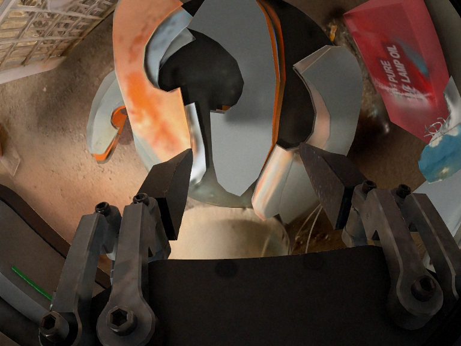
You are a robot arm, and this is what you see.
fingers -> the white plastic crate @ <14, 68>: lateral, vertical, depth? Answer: The gripper-frame move from the fingertips to the white plastic crate is 31.9 cm to the left, 8.2 cm up and 13.7 cm forward.
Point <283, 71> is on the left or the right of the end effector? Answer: For alignment with point <283, 71>, the direction of travel is right.
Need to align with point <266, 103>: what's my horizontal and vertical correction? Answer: The alignment correction needed for point <266, 103> in the tool frame is 1.8 cm to the right and 1.8 cm up.
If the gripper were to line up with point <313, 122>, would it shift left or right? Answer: Compared with the jaws, point <313, 122> is off to the right.
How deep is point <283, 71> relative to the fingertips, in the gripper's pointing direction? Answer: Along the gripper's pointing direction, point <283, 71> lies ahead of the fingertips by 5.6 cm.
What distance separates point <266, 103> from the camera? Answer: The camera is separated from point <266, 103> by 16.5 cm.
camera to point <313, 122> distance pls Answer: Point <313, 122> sits 18.9 cm from the camera.
